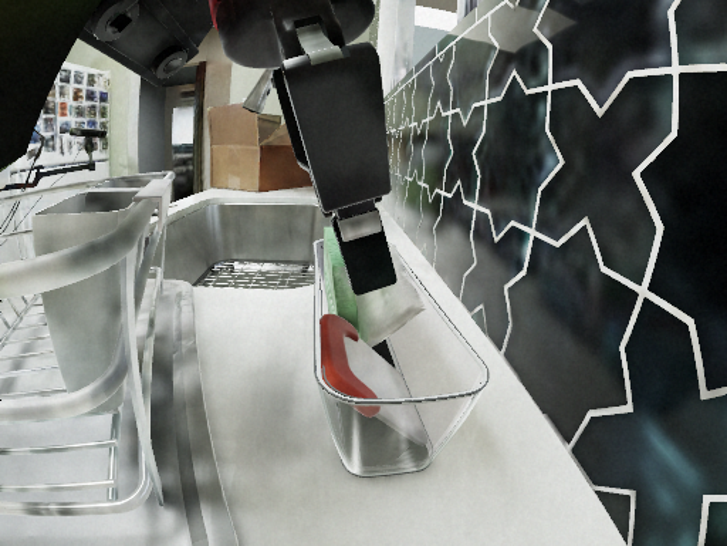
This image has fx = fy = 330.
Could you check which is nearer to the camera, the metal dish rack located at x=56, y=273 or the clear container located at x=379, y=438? The metal dish rack
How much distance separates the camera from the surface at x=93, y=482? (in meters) Approximately 0.081 m
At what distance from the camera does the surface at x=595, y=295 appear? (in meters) Approximately 0.149 m
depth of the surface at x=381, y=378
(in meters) Approximately 0.179 m
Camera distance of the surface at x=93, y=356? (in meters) Approximately 0.101 m
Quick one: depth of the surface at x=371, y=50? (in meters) Approximately 0.078 m
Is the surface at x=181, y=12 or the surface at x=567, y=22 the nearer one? The surface at x=181, y=12
